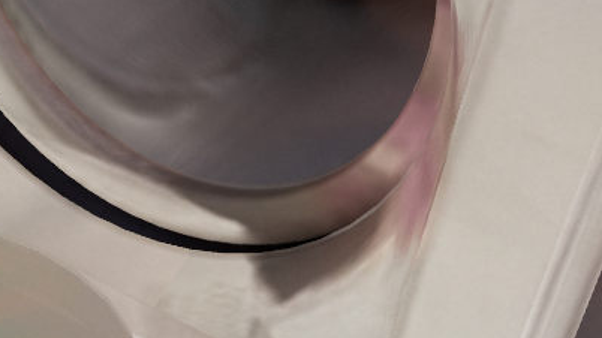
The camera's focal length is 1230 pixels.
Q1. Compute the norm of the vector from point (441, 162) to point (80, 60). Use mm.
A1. About 205 millimeters.

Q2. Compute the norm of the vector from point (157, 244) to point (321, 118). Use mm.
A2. About 106 millimeters.

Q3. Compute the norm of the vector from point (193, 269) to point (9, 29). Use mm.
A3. About 120 millimeters.

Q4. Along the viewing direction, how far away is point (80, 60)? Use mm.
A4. About 494 millimeters.

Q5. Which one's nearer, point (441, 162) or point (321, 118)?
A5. Point (441, 162).

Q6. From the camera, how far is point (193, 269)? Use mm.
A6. About 422 millimeters.

